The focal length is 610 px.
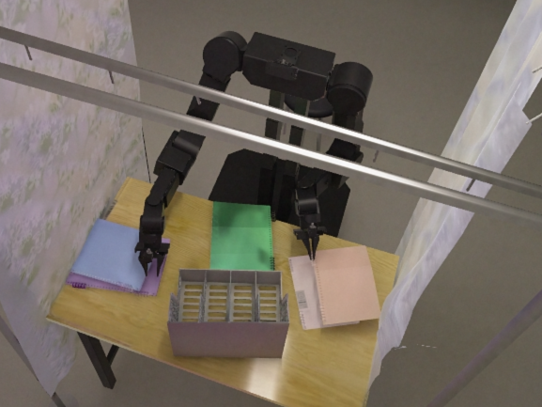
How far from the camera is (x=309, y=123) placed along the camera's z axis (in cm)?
77.4

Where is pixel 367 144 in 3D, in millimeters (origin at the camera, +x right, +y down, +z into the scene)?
(121, -74, 766)

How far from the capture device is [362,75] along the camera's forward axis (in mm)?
1812

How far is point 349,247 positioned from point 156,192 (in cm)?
65.2

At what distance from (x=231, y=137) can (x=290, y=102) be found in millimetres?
2151

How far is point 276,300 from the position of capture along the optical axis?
1.976m

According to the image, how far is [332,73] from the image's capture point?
183.8cm

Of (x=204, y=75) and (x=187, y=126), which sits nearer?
(x=187, y=126)

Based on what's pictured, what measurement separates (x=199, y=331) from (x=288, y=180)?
931 millimetres

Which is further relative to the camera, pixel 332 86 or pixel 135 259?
pixel 135 259

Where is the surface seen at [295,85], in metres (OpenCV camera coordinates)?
(0.074, -0.359, 1.851)

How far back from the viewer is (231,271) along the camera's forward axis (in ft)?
6.356

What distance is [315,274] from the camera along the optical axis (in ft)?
6.704

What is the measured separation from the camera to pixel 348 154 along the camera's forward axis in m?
2.117

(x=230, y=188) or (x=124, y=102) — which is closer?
(x=124, y=102)

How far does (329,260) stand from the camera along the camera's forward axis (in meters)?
1.981

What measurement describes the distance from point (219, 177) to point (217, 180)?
23 millimetres

